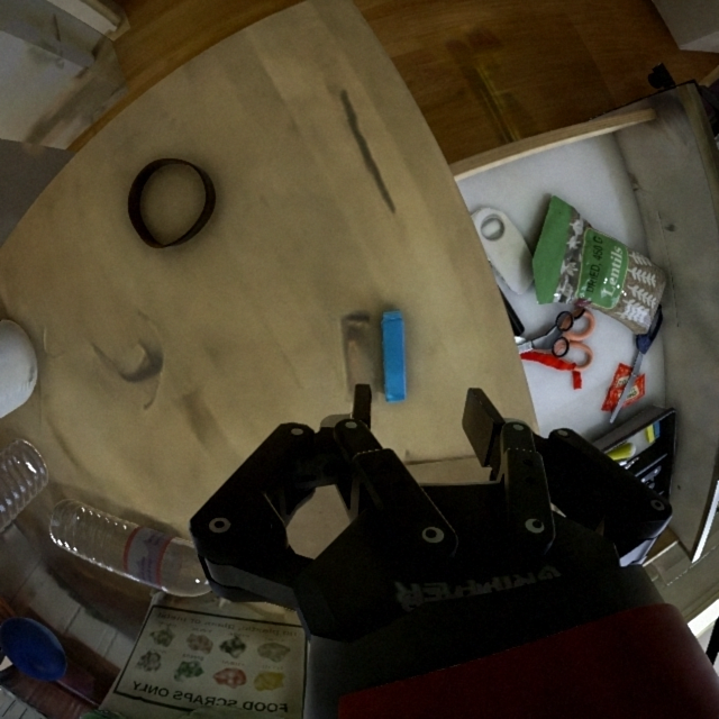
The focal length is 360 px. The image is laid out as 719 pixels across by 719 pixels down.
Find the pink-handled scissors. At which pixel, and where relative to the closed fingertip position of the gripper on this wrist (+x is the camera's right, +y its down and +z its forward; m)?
(546, 361), offset (0.209, -0.019, 0.238)

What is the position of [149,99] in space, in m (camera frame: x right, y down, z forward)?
(-0.137, -0.171, 0.160)

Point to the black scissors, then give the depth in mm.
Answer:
(547, 338), 399 mm

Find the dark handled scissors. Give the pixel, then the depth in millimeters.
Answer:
(646, 343), 404 millimeters

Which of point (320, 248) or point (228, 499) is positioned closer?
point (228, 499)

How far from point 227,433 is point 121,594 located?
0.36 meters

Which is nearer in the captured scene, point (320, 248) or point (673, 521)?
point (320, 248)

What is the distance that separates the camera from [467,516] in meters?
0.08

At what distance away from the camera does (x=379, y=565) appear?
6.8 centimetres

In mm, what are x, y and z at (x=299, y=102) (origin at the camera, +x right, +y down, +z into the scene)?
(-35, -150, 168)

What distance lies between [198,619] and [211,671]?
0.06 meters

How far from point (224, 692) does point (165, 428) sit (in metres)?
0.24

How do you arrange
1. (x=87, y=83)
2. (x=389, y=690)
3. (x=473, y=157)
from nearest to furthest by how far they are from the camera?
(x=389, y=690) < (x=473, y=157) < (x=87, y=83)

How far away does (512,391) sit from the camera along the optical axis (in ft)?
0.75

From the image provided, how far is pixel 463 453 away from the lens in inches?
9.62

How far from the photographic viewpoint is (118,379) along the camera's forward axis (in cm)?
22.4

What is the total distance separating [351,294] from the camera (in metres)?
0.21

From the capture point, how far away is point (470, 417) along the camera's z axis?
0.16 m

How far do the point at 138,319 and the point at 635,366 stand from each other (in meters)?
0.60

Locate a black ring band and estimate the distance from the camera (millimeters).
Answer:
(145,176), 174 millimeters

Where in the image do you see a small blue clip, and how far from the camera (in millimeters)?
(393,375), 211 millimeters

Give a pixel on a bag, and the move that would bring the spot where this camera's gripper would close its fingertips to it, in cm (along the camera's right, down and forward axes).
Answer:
(580, 267), offset (23.1, -12.9, 18.3)

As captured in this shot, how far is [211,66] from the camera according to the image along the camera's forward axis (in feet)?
0.51
